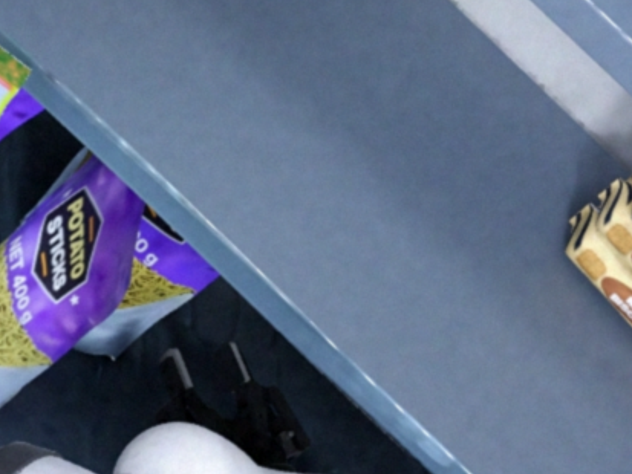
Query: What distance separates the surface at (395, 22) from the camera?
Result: 3.66 meters
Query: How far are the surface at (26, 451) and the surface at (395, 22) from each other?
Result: 0.65 meters
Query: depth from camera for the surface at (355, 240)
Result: 3.51 meters
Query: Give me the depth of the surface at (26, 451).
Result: 3.17 meters
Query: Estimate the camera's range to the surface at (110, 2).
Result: 3.49 meters
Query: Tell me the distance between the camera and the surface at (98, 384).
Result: 3.80 meters
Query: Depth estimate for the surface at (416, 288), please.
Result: 3.52 meters
